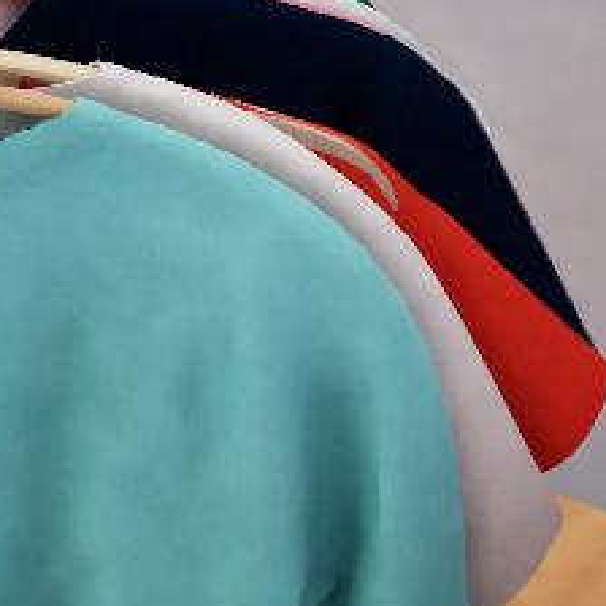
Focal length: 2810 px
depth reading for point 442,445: 103.2 cm
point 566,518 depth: 152.5 cm
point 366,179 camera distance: 105.9 cm
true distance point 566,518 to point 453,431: 47.3 cm
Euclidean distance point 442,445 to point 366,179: 10.6 cm
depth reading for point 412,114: 112.9 cm
